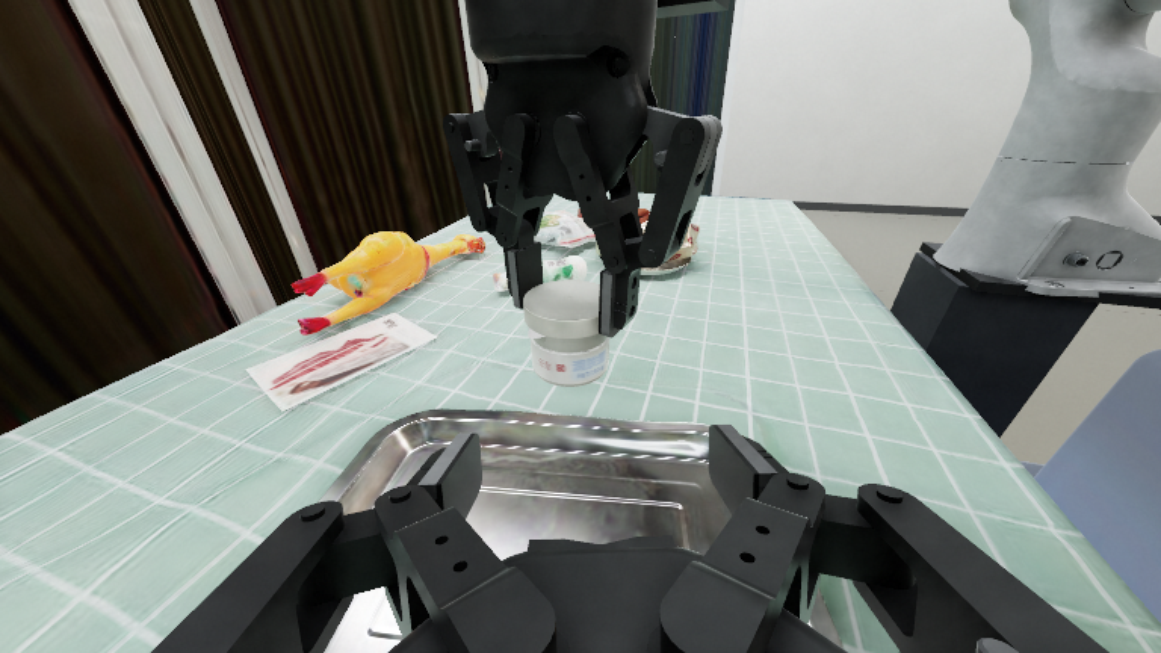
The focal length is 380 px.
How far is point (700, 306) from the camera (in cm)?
45.1
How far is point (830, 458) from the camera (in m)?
0.25
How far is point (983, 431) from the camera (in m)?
0.27
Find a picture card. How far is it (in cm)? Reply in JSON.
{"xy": [390, 331], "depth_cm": 40.3}
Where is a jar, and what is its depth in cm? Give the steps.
Location: (547, 365)
Opposite edges: (532, 356), (609, 362)
Size in pixels = sqrt((609 - 532)**2 + (362 - 356)**2) = 77 px
True size ~ 4.6 cm
Distance from the camera = focal length * true size / size in pixels = 380 * 4.6 / 77 = 22.7 cm
